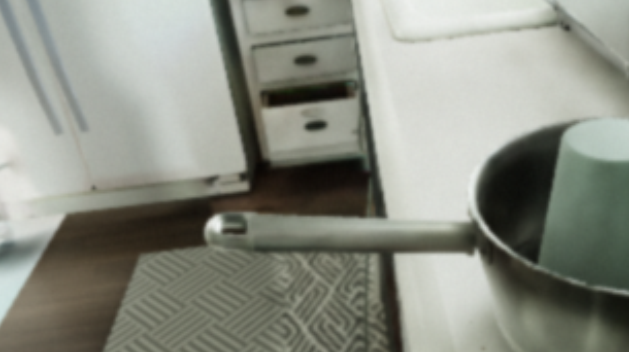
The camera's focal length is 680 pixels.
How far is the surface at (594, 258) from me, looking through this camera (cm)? About 36.7 centimeters.
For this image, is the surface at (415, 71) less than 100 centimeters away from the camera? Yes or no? yes
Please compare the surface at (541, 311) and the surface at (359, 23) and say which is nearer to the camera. Should be the surface at (541, 311).
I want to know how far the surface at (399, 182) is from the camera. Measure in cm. About 62.4 centimeters.
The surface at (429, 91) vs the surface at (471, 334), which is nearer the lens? The surface at (471, 334) is nearer.
